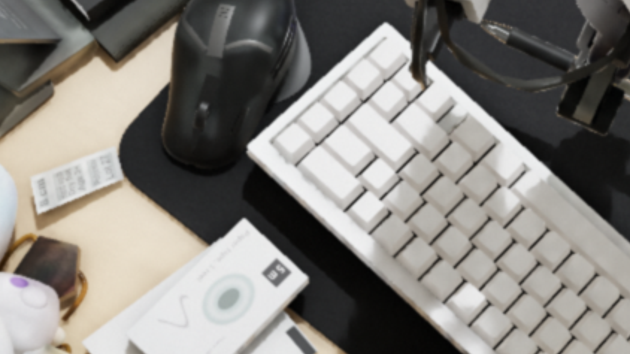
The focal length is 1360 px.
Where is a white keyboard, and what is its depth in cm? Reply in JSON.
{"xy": [547, 323], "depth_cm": 75.9}
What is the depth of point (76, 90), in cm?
79.8
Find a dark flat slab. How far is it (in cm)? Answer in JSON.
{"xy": [160, 0], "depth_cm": 80.6}
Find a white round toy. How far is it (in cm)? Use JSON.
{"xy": [6, 332], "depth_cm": 71.8}
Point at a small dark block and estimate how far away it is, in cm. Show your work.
Pixel: (66, 274)
Opposite edges: (13, 243), (86, 294)
Size in pixels = √((86 − 13)² + (294 − 243)²) = 89 px
True size ≈ 5.0 cm
Distance = focal length × true size ÷ size in pixels = 1360 × 5.0 ÷ 89 = 76.4 cm
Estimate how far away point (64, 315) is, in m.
0.76
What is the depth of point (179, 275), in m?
0.76
